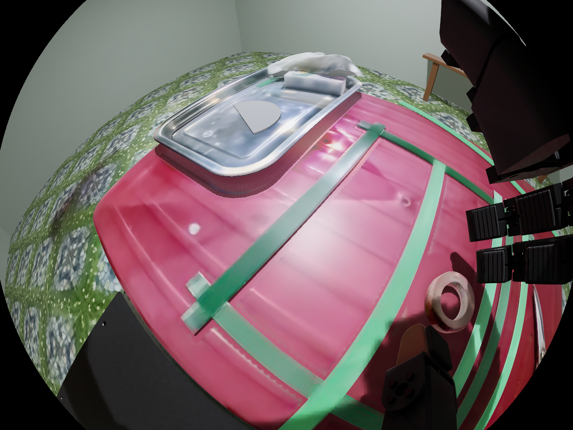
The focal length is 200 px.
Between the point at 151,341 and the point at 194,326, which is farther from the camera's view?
the point at 151,341

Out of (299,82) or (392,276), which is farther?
(299,82)

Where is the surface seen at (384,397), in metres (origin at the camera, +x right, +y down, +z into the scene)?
(0.038, 0.071, 0.049)

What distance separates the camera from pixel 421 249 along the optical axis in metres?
0.129

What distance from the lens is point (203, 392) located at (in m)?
0.144

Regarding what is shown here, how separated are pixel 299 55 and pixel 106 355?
1.900 feet

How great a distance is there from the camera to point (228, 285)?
12.5 cm

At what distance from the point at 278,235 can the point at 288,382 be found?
10.0 centimetres

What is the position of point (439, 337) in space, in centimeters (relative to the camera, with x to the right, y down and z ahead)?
(7.8, 6.2, 6.9)

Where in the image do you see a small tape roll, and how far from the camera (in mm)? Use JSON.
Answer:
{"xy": [459, 322], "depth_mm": 88}

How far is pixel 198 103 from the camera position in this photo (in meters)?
0.263

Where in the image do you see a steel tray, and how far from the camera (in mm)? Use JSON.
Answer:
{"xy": [213, 139], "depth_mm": 219}

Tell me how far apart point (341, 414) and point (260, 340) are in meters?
0.071

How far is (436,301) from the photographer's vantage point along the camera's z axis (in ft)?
0.328

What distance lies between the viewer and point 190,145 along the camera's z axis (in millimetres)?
220

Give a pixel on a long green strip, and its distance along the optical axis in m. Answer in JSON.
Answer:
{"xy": [480, 153], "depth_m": 0.195}

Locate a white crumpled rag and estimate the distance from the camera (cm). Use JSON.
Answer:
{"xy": [340, 68], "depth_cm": 24.8}

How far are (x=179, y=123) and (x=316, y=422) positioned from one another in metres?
0.358

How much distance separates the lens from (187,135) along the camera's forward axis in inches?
9.11

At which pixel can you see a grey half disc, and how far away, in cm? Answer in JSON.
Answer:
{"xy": [260, 115], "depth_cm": 23.7}

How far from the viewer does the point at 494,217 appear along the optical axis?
0.270 ft

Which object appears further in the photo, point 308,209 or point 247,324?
point 308,209
